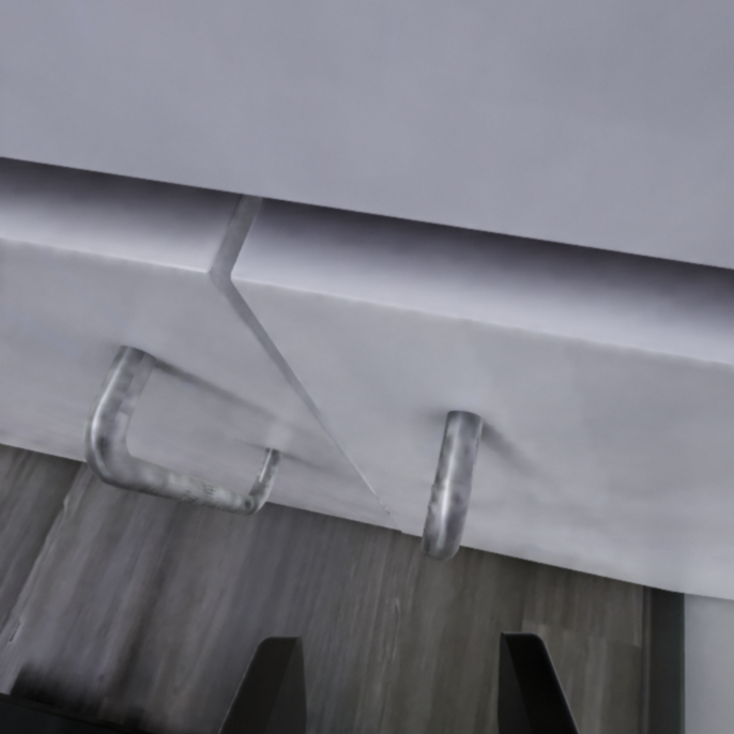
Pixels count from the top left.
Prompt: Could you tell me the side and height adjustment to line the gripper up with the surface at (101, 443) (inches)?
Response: Move 2.6 inches left and 1.4 inches up.

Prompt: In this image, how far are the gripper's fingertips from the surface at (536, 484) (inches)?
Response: The fingertips are 3.2 inches from the surface at (536, 484).

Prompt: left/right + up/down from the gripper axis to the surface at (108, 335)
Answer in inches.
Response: In the gripper's frame, pointing the fingers straight at the surface at (108, 335) calls for a shift of 2.5 inches left and 2.3 inches up.

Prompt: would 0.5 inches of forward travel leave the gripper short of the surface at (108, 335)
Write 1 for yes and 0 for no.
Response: 1

